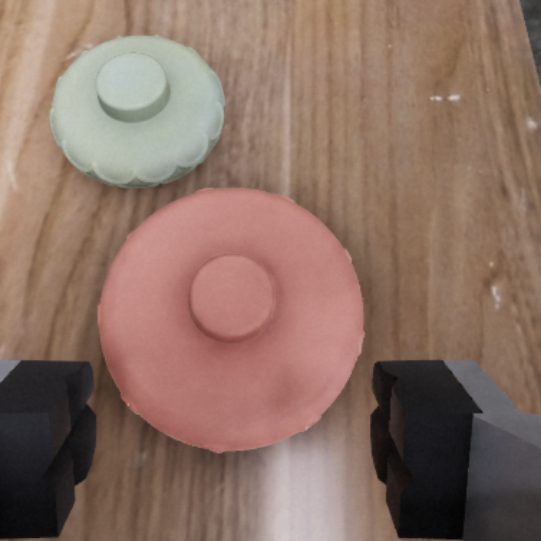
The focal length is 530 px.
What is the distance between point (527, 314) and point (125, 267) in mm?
139

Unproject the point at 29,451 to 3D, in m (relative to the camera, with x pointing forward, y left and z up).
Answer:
(0.068, 0.030, -0.022)

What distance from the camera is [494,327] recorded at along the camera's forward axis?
0.188m

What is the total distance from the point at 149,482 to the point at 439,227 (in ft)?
0.433

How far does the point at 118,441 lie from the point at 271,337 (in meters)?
0.058

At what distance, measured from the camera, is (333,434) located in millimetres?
175

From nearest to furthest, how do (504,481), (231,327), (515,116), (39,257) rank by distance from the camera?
(504,481)
(231,327)
(39,257)
(515,116)

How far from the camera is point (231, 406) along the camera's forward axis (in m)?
0.158

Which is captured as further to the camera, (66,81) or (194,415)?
(66,81)

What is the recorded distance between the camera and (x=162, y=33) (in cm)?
22.1

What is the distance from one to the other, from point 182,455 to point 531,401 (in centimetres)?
11.4

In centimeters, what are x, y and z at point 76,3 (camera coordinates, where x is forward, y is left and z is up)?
(22.4, 8.8, 12.1)

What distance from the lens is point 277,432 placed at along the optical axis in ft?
0.522

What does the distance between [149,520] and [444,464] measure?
0.397 ft

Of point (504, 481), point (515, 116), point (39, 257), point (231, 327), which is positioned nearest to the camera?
point (504, 481)

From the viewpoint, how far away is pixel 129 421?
172mm

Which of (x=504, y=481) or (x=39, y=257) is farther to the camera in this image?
(x=39, y=257)

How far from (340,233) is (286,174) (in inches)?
1.23

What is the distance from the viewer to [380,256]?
19.4 centimetres

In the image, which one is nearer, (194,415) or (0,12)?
(194,415)

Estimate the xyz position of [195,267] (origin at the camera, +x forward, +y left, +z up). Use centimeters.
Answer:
(17.0, 2.4, 0.1)

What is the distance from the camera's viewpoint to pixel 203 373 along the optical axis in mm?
160

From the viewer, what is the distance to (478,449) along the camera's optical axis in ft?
0.222
